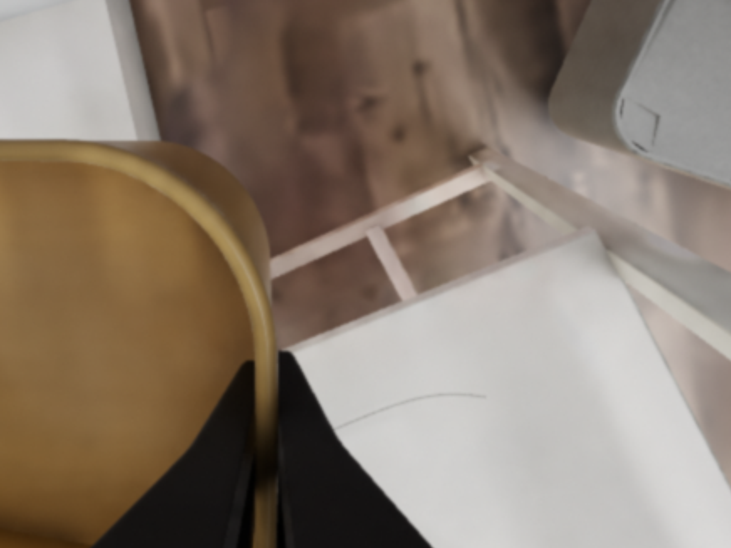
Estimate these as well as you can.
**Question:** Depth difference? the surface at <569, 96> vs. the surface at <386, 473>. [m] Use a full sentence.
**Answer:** The difference in camera distance, the surface at <569, 96> minus the surface at <386, 473>, is 0.190 meters.

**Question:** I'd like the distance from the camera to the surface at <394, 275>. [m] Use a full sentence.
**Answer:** Measured from the camera, the surface at <394, 275> is 0.779 meters away.

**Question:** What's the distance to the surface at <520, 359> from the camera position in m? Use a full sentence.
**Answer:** The depth of the surface at <520, 359> is 0.429 meters.

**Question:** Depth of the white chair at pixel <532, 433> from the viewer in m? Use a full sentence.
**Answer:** The white chair at pixel <532, 433> has a depth from the camera of 0.451 meters.

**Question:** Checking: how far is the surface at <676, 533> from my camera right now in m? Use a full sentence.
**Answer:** The surface at <676, 533> lies at roughly 0.478 meters from the camera.

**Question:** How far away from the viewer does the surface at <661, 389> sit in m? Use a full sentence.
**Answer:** From the viewpoint of this photo, the surface at <661, 389> is 0.437 meters away.

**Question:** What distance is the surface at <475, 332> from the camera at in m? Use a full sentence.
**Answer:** The surface at <475, 332> appears at a camera distance of 0.422 meters.

